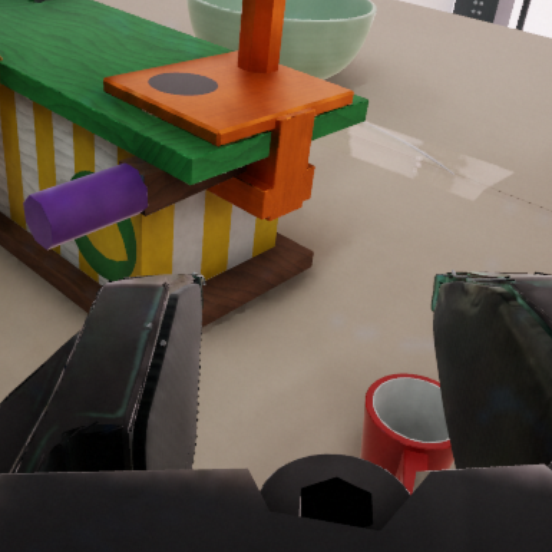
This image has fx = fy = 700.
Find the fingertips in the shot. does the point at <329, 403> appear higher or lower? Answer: lower
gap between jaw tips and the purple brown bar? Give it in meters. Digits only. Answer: 0.095
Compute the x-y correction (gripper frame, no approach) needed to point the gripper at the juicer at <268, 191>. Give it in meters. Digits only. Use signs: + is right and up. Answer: -0.003, -0.021
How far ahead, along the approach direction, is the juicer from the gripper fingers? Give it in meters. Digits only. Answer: 0.106
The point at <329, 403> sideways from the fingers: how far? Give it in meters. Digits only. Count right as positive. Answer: +0.016
